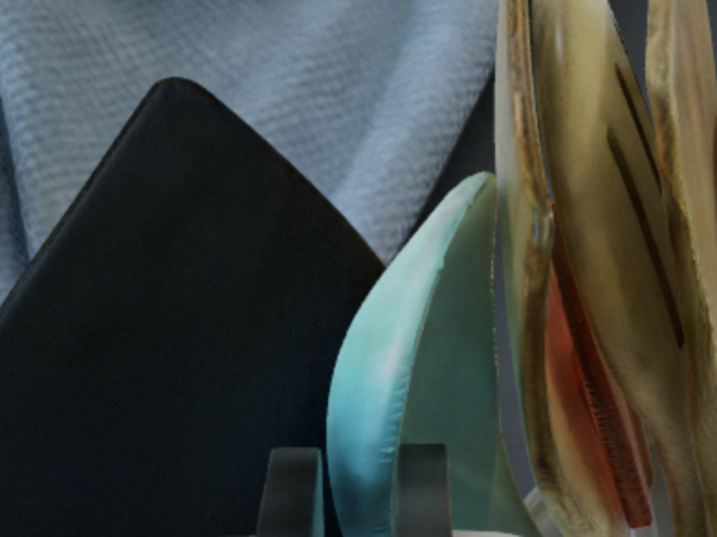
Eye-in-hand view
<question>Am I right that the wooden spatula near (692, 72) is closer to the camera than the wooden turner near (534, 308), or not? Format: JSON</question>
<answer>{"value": false}</answer>
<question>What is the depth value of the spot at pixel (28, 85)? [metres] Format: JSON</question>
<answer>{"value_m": 0.481}</answer>
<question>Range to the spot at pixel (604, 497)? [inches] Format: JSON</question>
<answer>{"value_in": 10.2}</answer>
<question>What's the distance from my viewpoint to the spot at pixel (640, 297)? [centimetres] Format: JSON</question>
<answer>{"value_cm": 22.7}</answer>
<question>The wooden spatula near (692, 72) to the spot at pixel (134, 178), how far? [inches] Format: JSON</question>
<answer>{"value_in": 3.6}</answer>
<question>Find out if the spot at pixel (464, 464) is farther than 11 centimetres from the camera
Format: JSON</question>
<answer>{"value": true}</answer>
